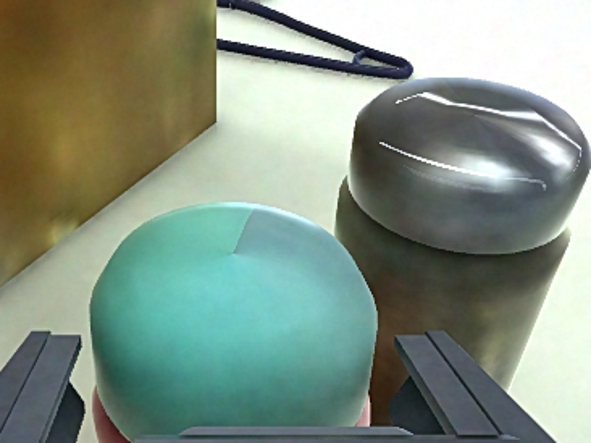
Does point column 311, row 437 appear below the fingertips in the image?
Yes.
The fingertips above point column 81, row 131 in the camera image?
No.
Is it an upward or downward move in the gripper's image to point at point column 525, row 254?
up
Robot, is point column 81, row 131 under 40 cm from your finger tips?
Yes.
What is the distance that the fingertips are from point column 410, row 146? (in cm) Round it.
8
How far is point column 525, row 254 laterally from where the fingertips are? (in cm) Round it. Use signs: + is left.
-9
